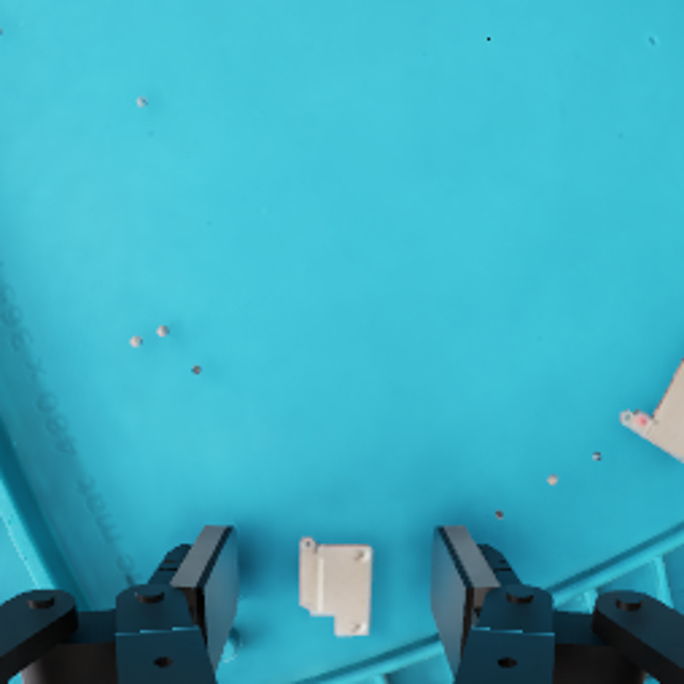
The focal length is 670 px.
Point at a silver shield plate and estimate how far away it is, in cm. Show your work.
Pixel: (340, 580)
Edge pixels: (299, 584), (371, 587)
Apparent span = √((371 − 299)² + (587 − 584)²) = 72 px
Physical span ≈ 1.7 cm
Depth = focal length × physical span / apparent span = 670 × 1.7 / 72 = 15.8 cm
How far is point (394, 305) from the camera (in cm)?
14.7
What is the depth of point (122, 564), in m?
0.154
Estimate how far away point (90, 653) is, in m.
0.098
